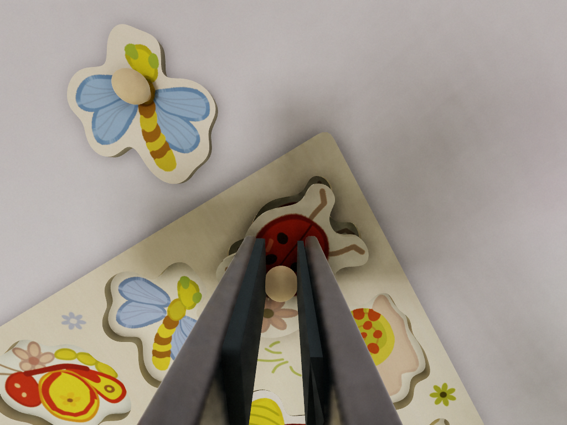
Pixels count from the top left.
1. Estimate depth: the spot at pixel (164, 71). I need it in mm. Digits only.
93
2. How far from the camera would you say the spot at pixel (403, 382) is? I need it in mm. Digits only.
110
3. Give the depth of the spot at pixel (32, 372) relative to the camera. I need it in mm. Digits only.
112
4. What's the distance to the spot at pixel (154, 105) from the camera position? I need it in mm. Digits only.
92
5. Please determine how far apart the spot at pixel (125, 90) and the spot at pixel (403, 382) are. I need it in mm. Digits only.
180
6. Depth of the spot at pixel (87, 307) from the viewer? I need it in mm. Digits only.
102
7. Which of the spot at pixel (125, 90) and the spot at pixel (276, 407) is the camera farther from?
spot at pixel (276, 407)
